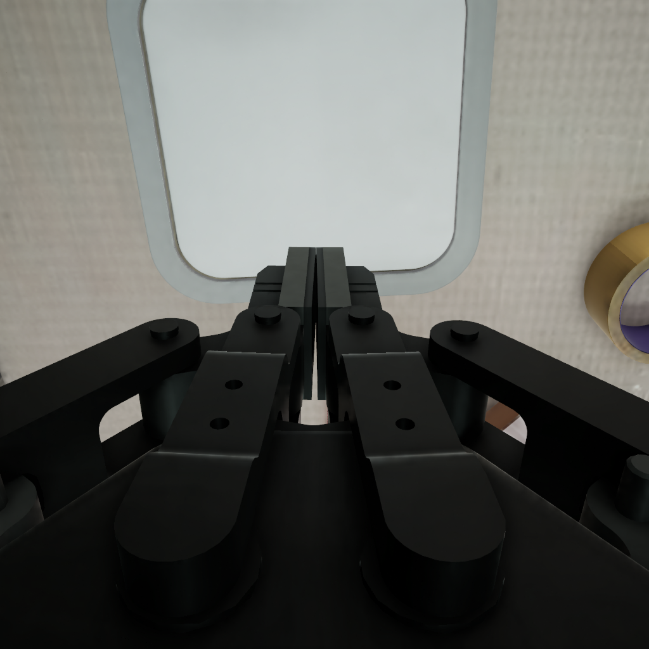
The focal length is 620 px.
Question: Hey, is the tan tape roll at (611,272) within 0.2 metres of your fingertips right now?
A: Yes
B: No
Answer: B

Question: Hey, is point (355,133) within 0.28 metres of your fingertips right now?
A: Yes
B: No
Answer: A

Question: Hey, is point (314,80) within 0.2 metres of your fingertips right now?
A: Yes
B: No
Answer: A

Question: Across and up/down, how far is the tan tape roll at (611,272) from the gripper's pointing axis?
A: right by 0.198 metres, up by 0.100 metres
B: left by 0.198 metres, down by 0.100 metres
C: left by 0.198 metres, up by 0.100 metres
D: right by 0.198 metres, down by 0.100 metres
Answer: D

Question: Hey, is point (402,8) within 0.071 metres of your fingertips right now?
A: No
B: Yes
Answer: A

